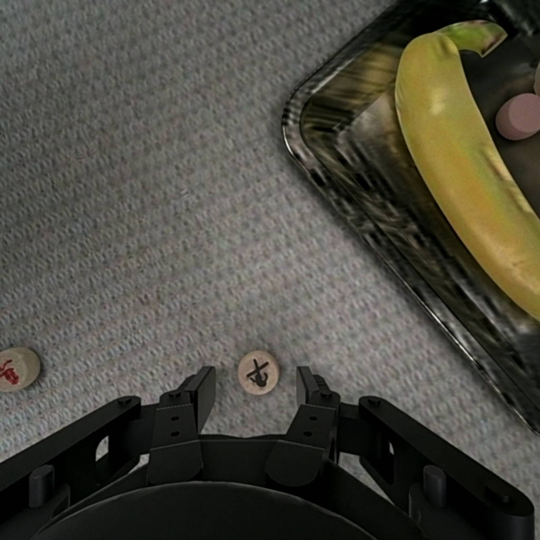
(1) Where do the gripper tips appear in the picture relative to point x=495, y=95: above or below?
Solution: below
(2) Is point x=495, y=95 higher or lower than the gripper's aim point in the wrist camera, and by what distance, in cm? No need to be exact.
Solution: up by 18cm
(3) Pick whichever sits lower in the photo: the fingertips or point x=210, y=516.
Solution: point x=210, y=516
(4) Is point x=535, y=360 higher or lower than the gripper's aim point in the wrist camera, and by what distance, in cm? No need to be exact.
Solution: up by 1cm
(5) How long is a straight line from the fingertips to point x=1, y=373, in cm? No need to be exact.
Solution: 15cm
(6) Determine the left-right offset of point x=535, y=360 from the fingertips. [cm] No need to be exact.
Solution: right by 17cm
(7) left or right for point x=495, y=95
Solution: right
